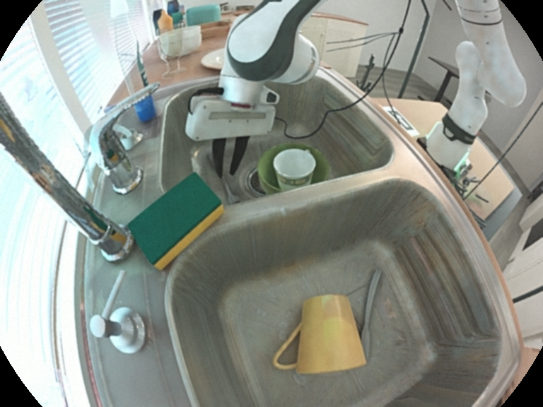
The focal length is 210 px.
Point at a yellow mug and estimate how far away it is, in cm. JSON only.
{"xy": [324, 318], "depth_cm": 26.6}
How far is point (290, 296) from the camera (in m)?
0.36
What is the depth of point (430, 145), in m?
0.52
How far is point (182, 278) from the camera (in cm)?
21.1
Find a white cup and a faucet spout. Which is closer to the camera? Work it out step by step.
White cup: at (295, 170), depth ≈ 48.6 cm
Faucet spout: at (122, 239), depth ≈ 19.5 cm
Depths: 19.5 < 48.6
Closer to the camera: faucet spout
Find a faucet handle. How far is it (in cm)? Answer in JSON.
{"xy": [104, 147], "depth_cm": 18.6}
